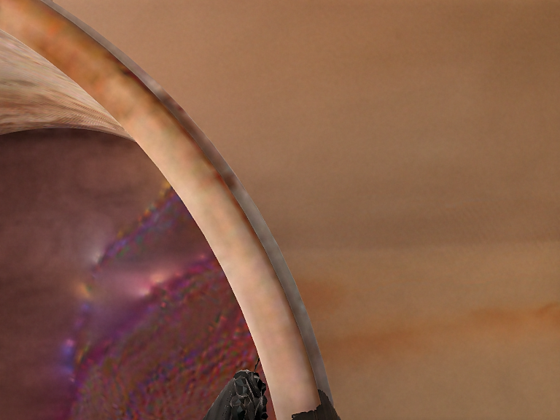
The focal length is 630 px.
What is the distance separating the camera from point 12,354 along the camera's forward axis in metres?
0.216

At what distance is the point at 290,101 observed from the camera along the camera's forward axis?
0.282 metres

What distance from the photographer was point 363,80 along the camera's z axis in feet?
0.933

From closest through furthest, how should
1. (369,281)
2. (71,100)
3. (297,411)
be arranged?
(297,411) < (71,100) < (369,281)

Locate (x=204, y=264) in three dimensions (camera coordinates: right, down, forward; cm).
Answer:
(-2.6, 1.9, 21.5)

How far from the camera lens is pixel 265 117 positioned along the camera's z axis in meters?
0.281

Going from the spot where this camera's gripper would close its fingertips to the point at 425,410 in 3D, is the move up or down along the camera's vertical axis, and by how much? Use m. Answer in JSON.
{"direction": "down", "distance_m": 0.057}

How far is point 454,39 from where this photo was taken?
11.33 inches

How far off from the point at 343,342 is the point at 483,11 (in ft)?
0.536

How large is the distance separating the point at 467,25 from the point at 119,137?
168 mm

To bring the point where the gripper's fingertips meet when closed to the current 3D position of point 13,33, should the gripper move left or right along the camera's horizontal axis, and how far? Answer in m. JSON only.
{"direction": "left", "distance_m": 0.035}

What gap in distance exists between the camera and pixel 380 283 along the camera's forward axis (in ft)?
0.910

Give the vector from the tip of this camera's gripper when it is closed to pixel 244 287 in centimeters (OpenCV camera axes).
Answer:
(-0.4, -2.0, -1.7)

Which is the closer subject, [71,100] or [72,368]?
[71,100]

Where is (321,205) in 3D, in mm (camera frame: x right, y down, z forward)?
(19, -2, 279)

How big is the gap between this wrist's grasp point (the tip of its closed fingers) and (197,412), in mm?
124

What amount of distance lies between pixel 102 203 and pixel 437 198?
0.146 meters

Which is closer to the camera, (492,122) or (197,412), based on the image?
(197,412)

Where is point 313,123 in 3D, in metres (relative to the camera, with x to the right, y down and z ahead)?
(0.015, -0.039, 0.282)

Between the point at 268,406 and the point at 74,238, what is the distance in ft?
0.292

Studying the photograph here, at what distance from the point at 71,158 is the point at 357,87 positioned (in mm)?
130

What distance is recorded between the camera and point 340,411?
0.273 m

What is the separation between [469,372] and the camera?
0.276 m

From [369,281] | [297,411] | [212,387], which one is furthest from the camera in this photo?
[369,281]

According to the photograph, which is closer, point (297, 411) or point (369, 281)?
point (297, 411)

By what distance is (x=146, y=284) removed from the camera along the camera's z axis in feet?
0.698
